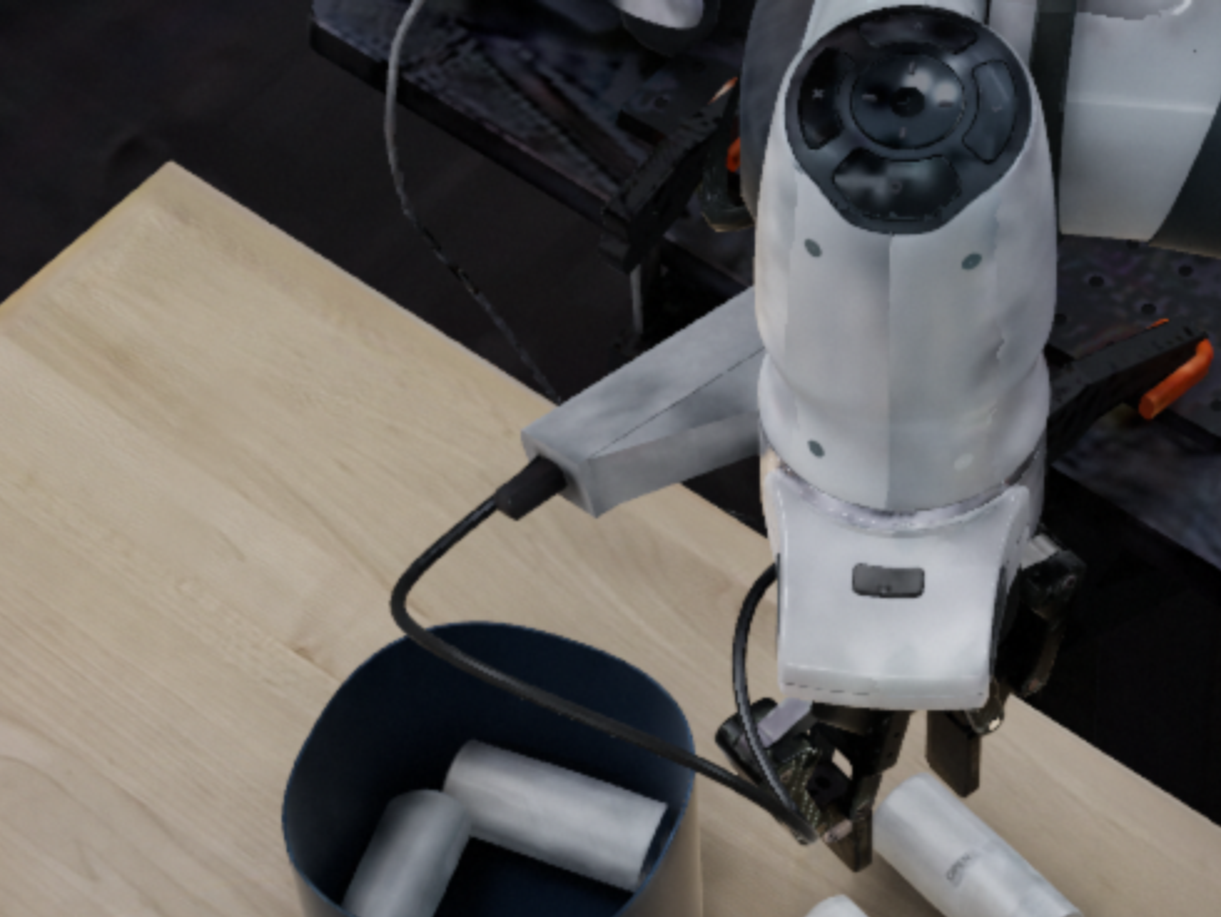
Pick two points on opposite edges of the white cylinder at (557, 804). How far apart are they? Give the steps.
True span ≈ 3.3 cm
Opposite edges: (539, 859), (569, 770)
Span in the image = sqrt((569 - 539)^2 + (859 - 770)^2) = 94 px
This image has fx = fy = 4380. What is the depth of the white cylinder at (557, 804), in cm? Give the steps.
Depth = focal length * true span / span in the image = 4380 * 3.3 / 94 = 153.8 cm
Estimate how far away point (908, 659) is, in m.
1.299
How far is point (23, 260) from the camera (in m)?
2.899
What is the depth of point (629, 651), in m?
1.633
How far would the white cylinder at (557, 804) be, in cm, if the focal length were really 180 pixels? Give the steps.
Depth = focal length * true span / span in the image = 180 * 3.3 / 94 = 6.3 cm
